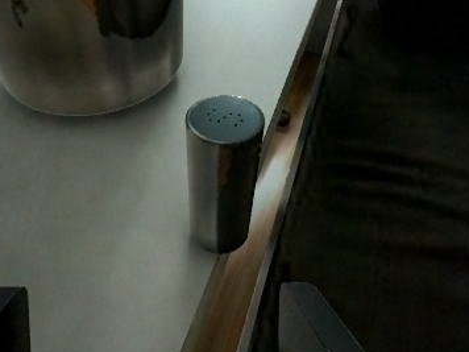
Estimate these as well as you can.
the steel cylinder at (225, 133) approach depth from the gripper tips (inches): 3
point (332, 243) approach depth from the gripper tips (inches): 14
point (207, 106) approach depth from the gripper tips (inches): 3
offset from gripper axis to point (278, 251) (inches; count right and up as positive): (5, -5)
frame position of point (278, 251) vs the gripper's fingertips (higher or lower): higher
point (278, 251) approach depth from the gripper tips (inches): 13
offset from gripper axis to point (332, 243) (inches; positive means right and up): (7, -4)
